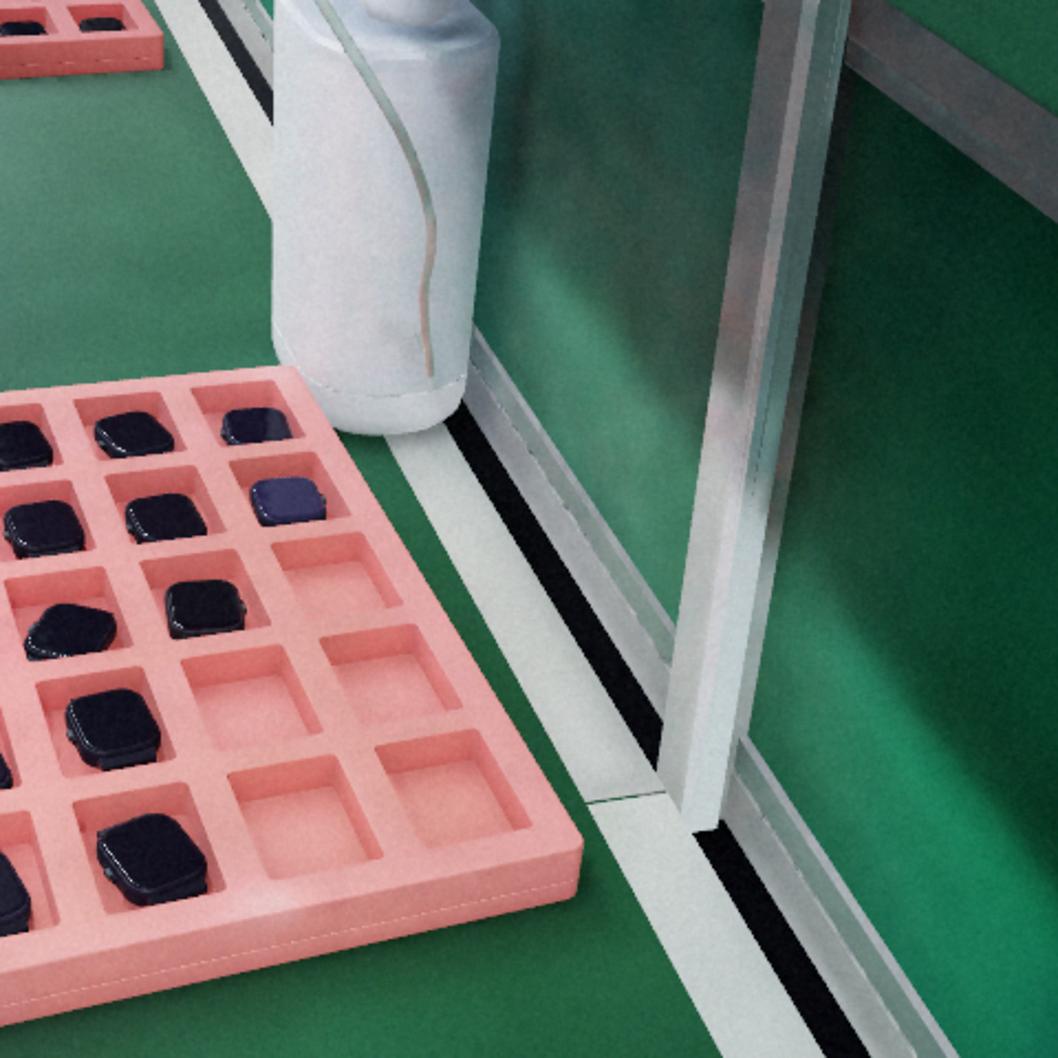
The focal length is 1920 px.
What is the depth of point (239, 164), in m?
1.721
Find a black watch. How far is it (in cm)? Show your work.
Location: (157, 845)
Opposite edges: (103, 869), (200, 849)
Apparent span = sqrt((200 - 103)^2 + (869 - 849)^2) = 99 px
True span ≈ 4.7 cm
Distance from the camera = focal length * true span / apparent span = 1920 * 4.7 / 99 = 91.2 cm
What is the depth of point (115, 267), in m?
1.530
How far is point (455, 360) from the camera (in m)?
1.314
